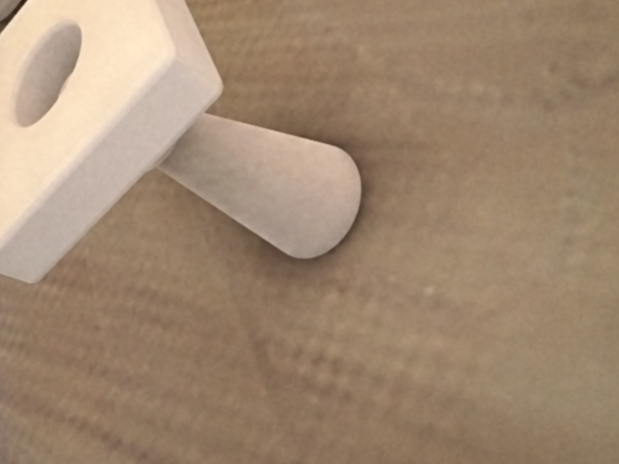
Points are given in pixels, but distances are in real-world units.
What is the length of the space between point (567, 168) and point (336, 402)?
0.199 ft

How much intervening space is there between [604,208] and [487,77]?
0.115 feet

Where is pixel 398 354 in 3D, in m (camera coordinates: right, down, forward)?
(0.016, 0.022, 0.141)

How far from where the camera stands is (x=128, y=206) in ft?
0.67

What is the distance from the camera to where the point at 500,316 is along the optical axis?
13.1cm

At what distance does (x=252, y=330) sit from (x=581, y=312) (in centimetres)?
7.0

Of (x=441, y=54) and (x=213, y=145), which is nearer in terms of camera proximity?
(x=213, y=145)

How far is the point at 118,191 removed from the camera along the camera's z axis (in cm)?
10.5

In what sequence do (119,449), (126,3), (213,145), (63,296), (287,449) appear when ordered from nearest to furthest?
1. (126,3)
2. (213,145)
3. (287,449)
4. (119,449)
5. (63,296)

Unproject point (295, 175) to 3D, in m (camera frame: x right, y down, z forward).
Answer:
(-0.003, -0.011, 0.143)

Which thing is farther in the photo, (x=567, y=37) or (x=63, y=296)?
(x=63, y=296)

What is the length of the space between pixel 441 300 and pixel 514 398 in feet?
0.07

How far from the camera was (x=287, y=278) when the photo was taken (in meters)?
0.16

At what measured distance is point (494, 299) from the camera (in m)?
0.13

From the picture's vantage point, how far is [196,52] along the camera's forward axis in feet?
0.33

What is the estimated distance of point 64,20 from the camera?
116 mm

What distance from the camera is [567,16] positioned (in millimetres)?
137
